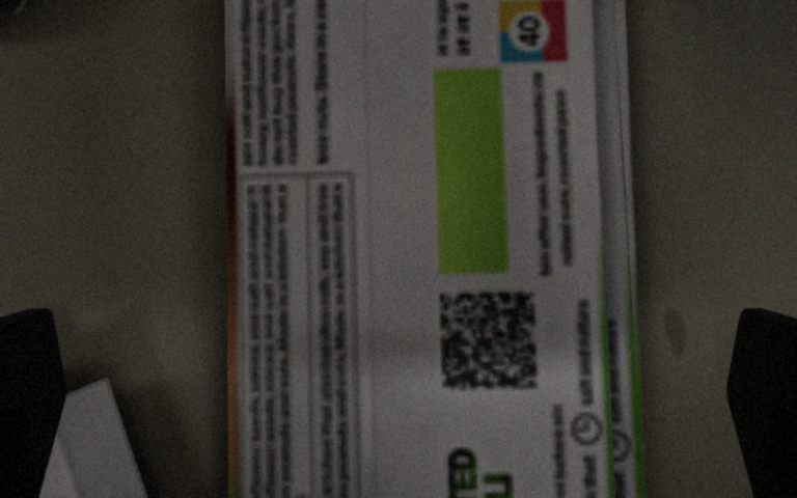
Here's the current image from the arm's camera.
After going 12 cm forward, am I still short of point x=542, y=366? Return a boolean. Answer: False
In the wrist-mounted camera's picture, how far above or below the tool's aim does point x=542, y=366 appear? No need to be exact. Answer: Down: 4 cm.
Identify whether point x=702, y=267 is left or right of the gripper in the image. Answer: Right.
Teleop check — nudging the hand 3 cm forward, would it still be short of point x=573, y=322? Return a boolean. Answer: True
teleop check: sideways distance from claw to point x=573, y=322? No need to be exact. Answer: Right: 4 cm.
